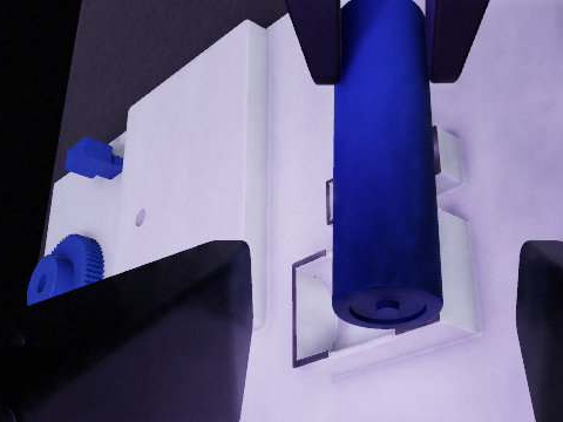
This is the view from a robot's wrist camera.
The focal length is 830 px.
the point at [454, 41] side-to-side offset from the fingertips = 11 millimeters to the right.
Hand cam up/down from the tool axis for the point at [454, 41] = Up.
